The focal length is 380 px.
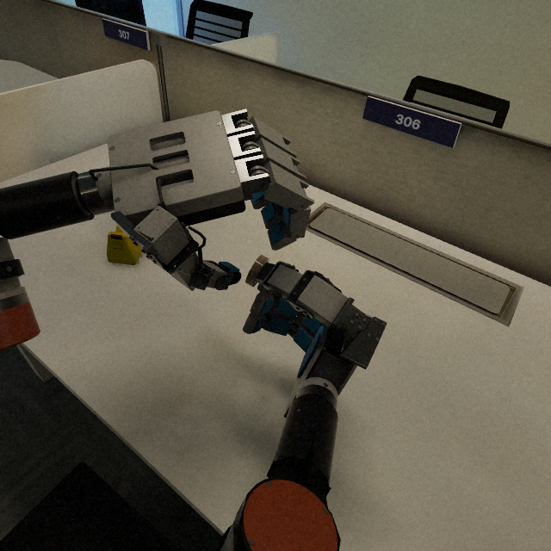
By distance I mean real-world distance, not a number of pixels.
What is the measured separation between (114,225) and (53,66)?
45.65 inches

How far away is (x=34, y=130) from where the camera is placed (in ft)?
3.218

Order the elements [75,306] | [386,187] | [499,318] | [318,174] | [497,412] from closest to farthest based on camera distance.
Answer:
[497,412]
[75,306]
[499,318]
[386,187]
[318,174]

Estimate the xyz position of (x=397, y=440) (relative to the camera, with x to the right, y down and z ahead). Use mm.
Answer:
(179, 242, 555)

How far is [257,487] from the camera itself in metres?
0.260

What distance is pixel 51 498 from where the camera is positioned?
2.582 ft

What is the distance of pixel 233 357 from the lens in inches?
25.14

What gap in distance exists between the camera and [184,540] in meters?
1.061

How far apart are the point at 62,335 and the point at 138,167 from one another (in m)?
0.438

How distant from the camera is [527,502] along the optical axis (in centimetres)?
50.6

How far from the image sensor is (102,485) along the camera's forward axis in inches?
31.88

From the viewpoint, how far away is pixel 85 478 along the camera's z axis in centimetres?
81.8

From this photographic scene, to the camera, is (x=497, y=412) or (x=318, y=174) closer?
(x=497, y=412)

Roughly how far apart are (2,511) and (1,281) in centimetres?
112.5

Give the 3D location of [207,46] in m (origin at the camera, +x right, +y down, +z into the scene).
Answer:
(-0.189, -0.639, 1.055)

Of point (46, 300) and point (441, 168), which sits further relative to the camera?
point (441, 168)

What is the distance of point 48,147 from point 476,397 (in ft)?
3.841
